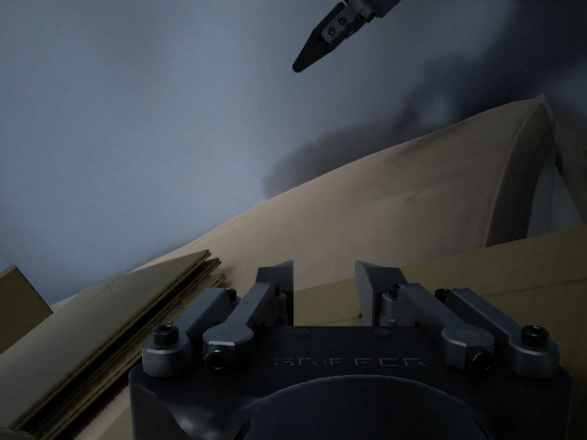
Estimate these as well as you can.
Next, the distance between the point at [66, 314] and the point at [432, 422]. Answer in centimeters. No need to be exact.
60cm
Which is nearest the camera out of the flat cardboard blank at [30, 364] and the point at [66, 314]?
The flat cardboard blank at [30, 364]
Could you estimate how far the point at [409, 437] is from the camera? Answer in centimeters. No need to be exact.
7cm
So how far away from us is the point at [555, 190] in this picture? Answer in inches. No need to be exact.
23in
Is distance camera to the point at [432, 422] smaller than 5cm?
No
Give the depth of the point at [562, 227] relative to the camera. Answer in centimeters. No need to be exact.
55cm
